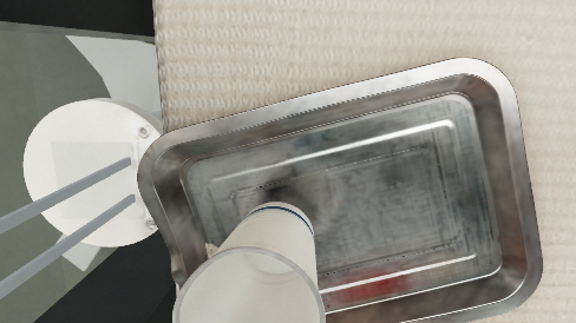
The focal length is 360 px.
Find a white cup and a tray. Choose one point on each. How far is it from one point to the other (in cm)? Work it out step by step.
White cup: at (264, 261), depth ~ 25.7 cm
Tray: at (404, 217), depth ~ 25.9 cm
Gap in the image plane ~ 10.5 cm
Depth gap = 25.9 - 25.7 = 0.2 cm
Total distance = sqrt(gap in the image plane**2 + depth gap**2) = sqrt(10.5**2 + 0.2**2) = 10.5 cm
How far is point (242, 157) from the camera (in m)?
0.250
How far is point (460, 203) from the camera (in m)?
0.256
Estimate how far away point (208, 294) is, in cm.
20.8
